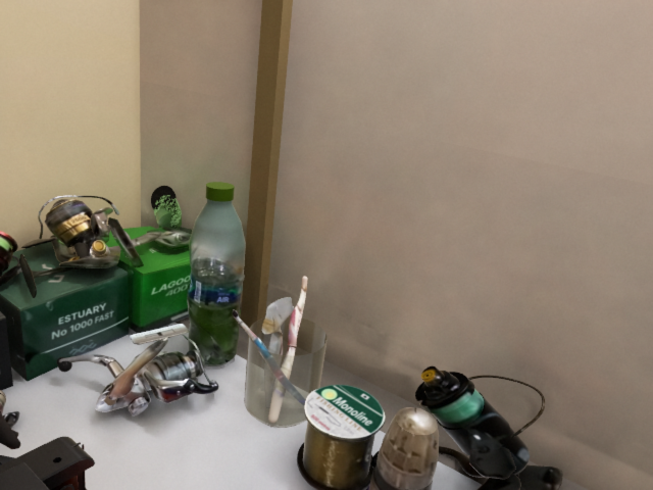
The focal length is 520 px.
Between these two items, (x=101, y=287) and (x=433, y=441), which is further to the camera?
(x=101, y=287)

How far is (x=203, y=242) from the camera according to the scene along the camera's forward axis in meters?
0.57

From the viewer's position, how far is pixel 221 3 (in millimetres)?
638

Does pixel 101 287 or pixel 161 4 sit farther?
pixel 161 4

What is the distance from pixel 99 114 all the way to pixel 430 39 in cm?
47.1

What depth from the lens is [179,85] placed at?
0.71 metres

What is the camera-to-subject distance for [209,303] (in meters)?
0.59

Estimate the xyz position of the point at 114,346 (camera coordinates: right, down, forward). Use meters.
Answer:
(-0.263, 0.126, 0.641)

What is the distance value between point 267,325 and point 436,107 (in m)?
0.28

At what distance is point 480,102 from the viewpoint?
489 mm

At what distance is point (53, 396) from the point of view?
54.3 cm

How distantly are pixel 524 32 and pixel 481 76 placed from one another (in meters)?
0.05

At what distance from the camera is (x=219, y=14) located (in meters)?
0.64

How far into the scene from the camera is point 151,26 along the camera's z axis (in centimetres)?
71.7

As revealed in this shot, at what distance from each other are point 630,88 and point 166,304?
0.57 meters

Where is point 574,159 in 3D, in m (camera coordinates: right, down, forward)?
(0.218, -0.075, 0.454)

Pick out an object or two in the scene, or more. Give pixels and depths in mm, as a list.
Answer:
- plastic bottle (214, 270): 576 mm
- fishing reel (172, 369): 557 mm
